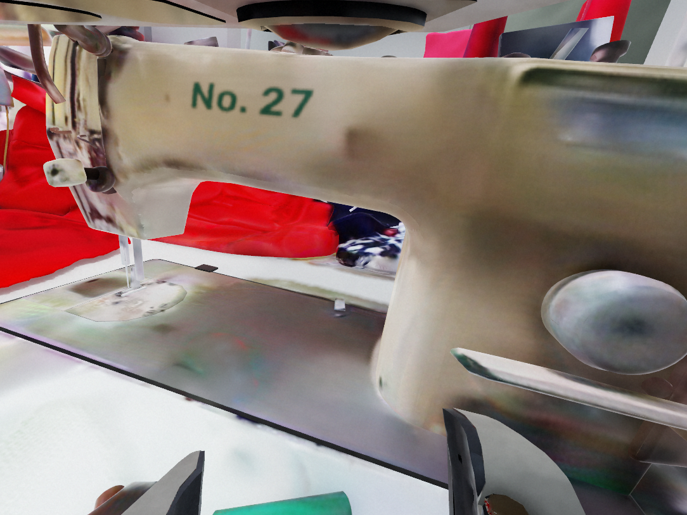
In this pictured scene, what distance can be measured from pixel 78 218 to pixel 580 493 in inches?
28.31

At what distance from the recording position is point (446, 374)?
15.7 cm

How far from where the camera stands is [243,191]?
0.586m

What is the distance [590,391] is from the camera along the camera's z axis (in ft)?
0.389

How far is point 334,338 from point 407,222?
0.472 feet

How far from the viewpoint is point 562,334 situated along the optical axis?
120mm

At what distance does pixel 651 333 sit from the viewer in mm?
107

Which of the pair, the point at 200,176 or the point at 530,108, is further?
the point at 200,176

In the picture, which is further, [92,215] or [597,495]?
[92,215]

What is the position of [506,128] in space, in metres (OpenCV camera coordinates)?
(0.072, -0.057, 0.117)

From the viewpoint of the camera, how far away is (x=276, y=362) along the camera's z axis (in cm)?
20.3

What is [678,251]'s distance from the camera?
114mm

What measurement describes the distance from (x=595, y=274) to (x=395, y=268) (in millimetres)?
337

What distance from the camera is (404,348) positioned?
0.168 meters

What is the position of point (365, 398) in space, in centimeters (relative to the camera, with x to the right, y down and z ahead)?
(1.5, 10.1, 18.4)

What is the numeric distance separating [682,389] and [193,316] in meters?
0.328

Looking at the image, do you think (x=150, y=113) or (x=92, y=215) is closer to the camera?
(x=150, y=113)
